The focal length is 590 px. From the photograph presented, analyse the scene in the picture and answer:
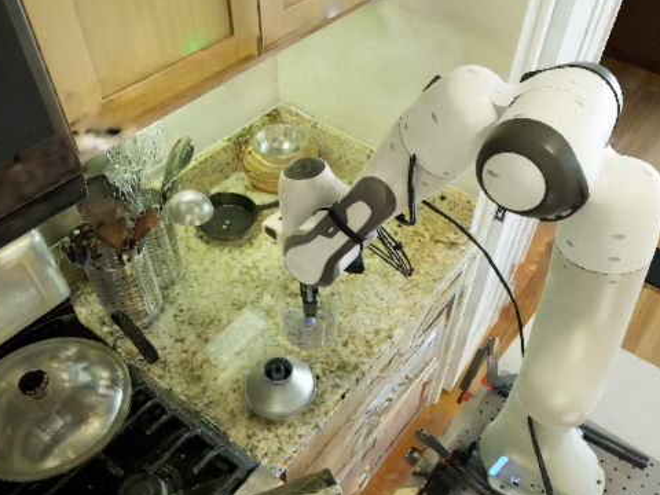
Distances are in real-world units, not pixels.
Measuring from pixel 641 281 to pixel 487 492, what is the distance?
511 mm

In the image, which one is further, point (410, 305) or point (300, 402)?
point (410, 305)

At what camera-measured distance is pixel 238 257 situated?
4.545 feet

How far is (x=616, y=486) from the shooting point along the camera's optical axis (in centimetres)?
102.2

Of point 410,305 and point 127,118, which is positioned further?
point 410,305

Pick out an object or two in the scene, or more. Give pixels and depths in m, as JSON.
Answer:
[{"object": "bowl", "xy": [279, 138], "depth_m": 1.547}, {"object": "pan lid", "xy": [61, 387], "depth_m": 0.990}]

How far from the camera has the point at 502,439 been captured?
972 millimetres

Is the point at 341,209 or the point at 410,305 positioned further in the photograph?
the point at 410,305

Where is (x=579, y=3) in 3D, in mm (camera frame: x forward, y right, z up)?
(1174, 492, 479)

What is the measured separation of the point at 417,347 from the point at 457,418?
0.369m

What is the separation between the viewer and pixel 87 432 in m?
0.954

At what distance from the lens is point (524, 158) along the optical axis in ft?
1.872

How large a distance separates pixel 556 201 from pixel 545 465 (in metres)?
0.510

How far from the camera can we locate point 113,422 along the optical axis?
983mm

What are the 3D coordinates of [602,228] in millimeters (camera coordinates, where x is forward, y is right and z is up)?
(621, 291, 20)

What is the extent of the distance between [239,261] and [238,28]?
57.1 cm

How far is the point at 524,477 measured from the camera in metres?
0.968

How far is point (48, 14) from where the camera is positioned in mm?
704
